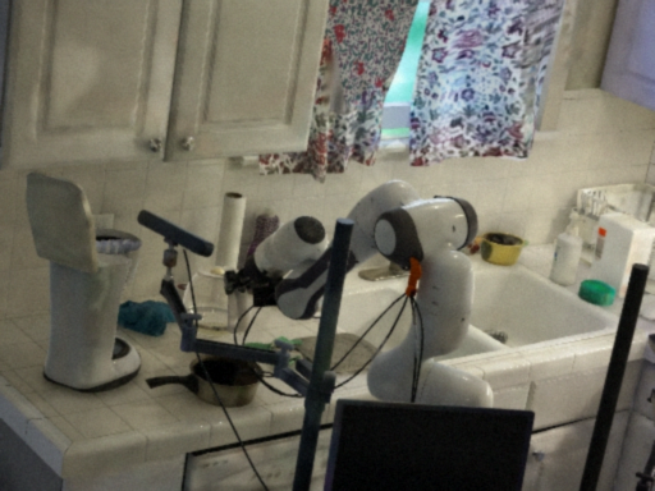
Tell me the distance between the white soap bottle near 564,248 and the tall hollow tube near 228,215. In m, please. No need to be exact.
1.1 m

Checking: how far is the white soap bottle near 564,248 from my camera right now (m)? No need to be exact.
4.3 m

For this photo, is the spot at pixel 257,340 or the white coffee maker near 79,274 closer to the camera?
the white coffee maker near 79,274

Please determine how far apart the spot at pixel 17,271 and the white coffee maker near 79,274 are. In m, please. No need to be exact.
0.4 m

